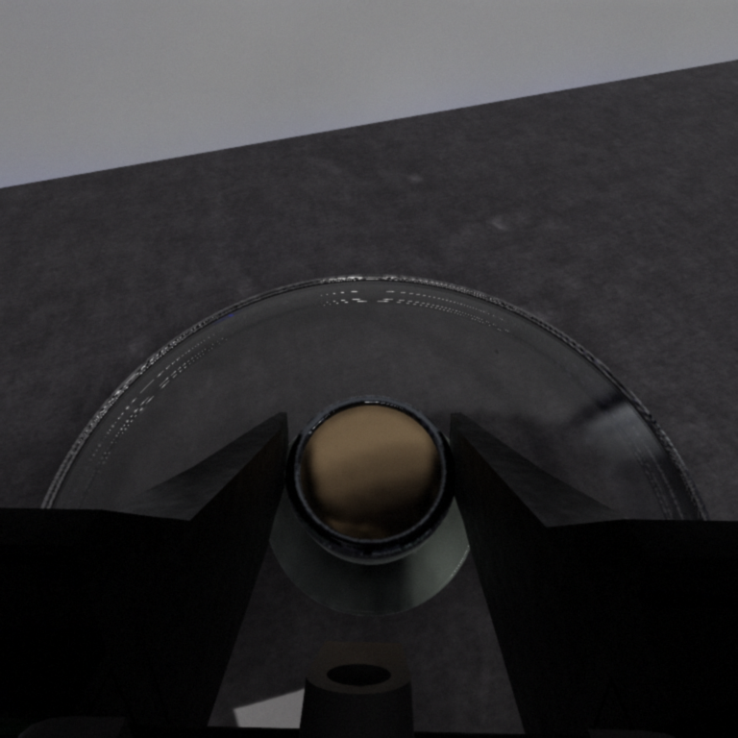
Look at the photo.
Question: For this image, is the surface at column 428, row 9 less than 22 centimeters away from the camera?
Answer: No.

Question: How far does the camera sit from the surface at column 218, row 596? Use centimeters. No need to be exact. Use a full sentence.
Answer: In this image, the depth of the surface at column 218, row 596 is roughly 9 centimeters.

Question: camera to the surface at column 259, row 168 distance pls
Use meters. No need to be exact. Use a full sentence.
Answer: In camera coordinates, the surface at column 259, row 168 has a depth of 0.36 meters.

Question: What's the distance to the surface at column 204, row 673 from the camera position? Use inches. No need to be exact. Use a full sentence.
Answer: The depth of the surface at column 204, row 673 is 3 inches.

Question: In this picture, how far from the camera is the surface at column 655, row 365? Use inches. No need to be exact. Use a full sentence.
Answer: From the lens, the surface at column 655, row 365 is about 10 inches away.

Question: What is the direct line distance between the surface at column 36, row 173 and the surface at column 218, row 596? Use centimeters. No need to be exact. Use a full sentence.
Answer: From the surface at column 36, row 173 to the surface at column 218, row 596 it is 40 centimeters.

